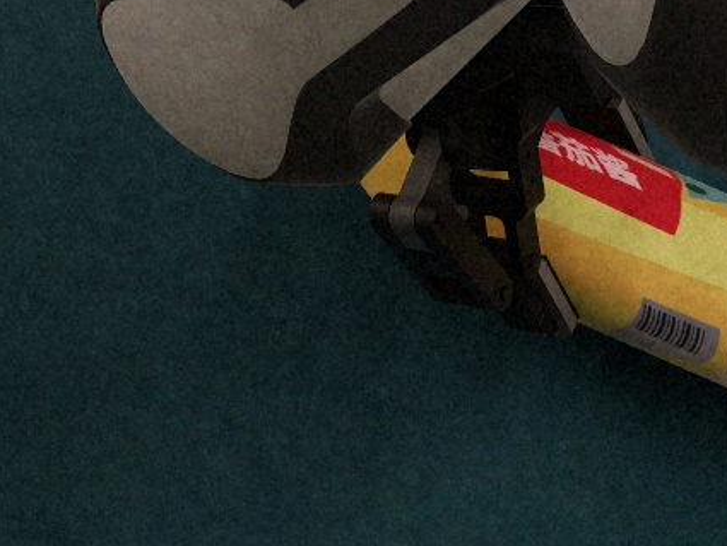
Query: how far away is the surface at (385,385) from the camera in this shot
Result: Approx. 1.47 m.
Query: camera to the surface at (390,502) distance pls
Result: Approx. 1.45 m.
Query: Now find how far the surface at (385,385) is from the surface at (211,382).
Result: Approx. 0.06 m.
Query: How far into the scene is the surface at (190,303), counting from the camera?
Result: Approx. 1.48 m.
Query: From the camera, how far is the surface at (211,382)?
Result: Approx. 1.46 m.
